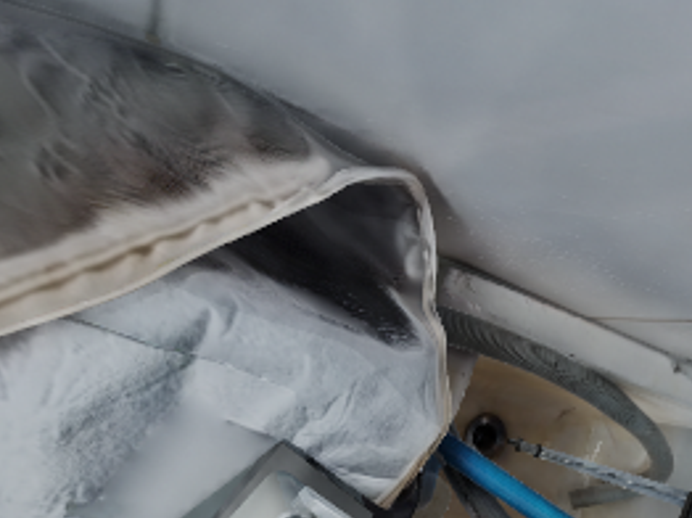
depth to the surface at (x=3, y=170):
20.9 cm
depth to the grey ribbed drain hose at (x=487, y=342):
44.9 cm
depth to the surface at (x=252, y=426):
22.6 cm
